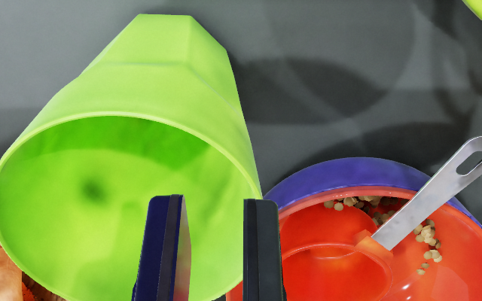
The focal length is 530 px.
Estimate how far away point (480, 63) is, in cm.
25.7
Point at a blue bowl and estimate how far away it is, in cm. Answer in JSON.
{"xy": [379, 171], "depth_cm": 25.4}
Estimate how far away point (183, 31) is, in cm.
21.5
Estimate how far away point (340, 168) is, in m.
0.26
